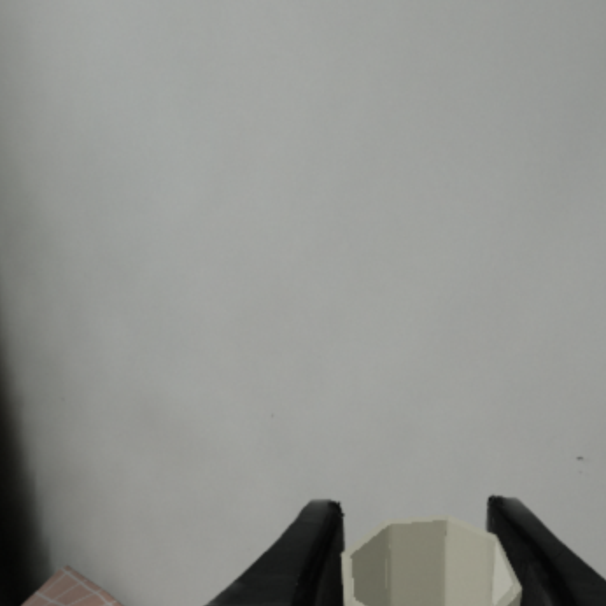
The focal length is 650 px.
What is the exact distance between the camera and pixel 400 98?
37.5 centimetres

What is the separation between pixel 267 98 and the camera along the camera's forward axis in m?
0.459

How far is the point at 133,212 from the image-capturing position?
61.9cm

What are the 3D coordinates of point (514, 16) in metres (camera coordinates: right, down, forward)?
(0.101, -0.133, 0.316)

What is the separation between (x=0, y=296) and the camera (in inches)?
36.28

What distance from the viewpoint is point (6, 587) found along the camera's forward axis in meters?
1.243

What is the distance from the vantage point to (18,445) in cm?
100.4

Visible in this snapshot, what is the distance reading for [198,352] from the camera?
58.2 centimetres

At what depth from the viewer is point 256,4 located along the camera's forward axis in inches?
17.76

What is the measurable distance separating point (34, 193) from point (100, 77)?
0.208 metres

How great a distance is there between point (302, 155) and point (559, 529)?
28.1 centimetres

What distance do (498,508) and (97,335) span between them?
0.677 meters

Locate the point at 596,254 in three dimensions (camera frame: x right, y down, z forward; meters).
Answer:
(0.139, -0.023, 0.299)

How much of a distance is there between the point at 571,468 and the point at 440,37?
234mm

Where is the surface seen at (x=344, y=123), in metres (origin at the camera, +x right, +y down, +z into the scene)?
(0.027, -0.106, 0.410)

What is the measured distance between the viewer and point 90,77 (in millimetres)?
631
